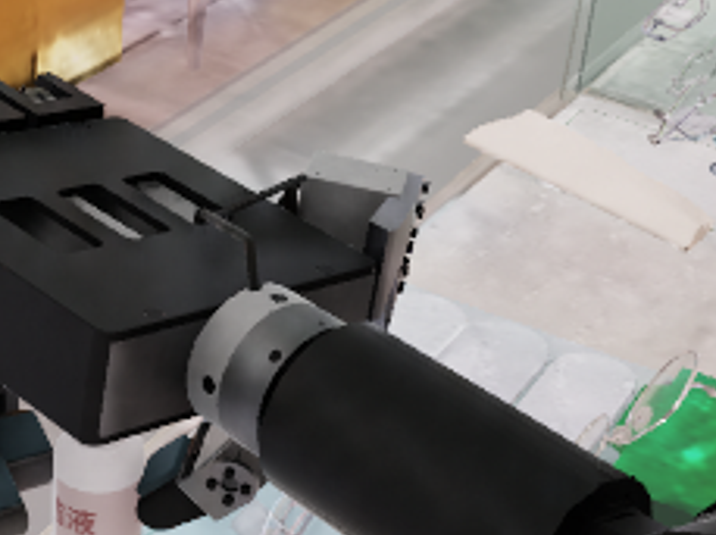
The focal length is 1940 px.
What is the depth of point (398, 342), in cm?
49.6
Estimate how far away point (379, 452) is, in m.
0.467
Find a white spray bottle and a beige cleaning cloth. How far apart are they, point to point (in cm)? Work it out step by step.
White spray bottle: at (92, 495), depth ≈ 65.1 cm
Beige cleaning cloth: at (651, 198), depth ≈ 102.6 cm
Gap in the image plane ≈ 26.1 cm
Depth gap = 102.6 − 65.1 = 37.5 cm
Distance = √(gap in the image plane² + depth gap²) = √(26.1² + 37.5²) = 45.7 cm
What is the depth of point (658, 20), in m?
1.223
